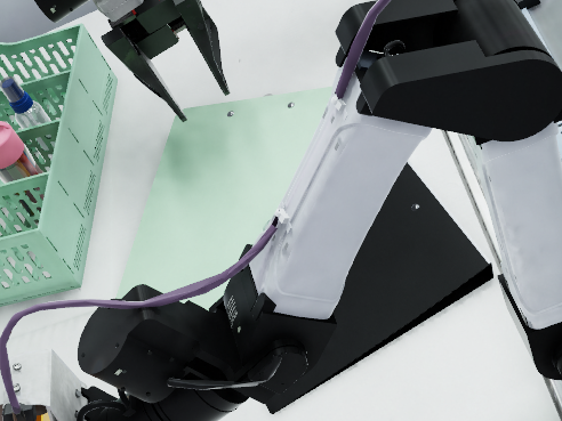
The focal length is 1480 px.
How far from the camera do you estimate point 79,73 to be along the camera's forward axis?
5.462 feet

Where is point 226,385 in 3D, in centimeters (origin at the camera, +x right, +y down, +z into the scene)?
(-3.7, 12.1, 102.7)

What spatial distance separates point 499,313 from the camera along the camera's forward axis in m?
1.309

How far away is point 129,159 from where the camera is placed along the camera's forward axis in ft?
5.438

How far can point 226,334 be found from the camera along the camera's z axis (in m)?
1.066

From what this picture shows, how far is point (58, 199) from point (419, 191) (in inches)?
15.06

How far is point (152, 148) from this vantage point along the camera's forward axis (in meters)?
1.654

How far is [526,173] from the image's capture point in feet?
3.232

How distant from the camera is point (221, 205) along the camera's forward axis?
5.008ft

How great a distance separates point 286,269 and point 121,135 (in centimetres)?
73.2

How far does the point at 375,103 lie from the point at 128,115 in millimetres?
851

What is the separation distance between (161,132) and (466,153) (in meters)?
0.380

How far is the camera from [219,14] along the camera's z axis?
177.8 cm

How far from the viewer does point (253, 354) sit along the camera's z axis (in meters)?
1.026

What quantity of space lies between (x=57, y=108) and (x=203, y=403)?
71.4cm

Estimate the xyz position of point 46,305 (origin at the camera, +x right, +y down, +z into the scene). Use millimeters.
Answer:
(-157, 64, 1001)

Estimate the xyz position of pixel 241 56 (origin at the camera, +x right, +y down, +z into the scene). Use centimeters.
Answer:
(-4.5, -17.7, 170.5)
